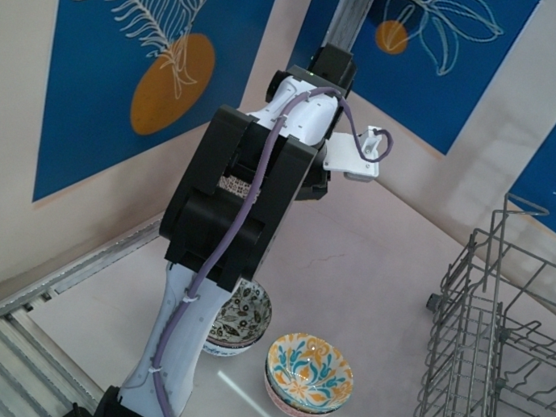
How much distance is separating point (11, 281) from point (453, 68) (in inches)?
30.94

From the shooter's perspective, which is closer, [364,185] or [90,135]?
[90,135]

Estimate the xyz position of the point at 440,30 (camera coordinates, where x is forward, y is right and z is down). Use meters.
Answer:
(1.252, 0.273, -0.300)

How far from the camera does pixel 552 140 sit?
1.210 meters

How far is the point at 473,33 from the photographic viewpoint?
1.220 metres

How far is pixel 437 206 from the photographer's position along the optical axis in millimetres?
1391

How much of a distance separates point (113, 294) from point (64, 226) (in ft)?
0.388

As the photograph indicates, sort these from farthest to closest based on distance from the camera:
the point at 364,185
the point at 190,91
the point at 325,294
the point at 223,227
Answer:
the point at 364,185
the point at 325,294
the point at 190,91
the point at 223,227

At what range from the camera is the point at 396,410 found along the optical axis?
1055mm

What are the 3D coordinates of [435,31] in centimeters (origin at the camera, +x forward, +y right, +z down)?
(125.8, 26.6, -29.9)

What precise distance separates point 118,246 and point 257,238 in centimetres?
61.2

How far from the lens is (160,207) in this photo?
124.7 cm

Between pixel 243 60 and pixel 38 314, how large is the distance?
0.483 metres

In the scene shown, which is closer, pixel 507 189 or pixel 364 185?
pixel 507 189

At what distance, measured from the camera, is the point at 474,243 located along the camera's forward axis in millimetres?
1111

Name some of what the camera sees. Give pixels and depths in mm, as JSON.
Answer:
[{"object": "grey wire dish rack", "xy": [500, 335], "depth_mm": 1164}]

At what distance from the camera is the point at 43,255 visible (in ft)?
3.437

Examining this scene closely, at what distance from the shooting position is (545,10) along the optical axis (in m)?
1.137
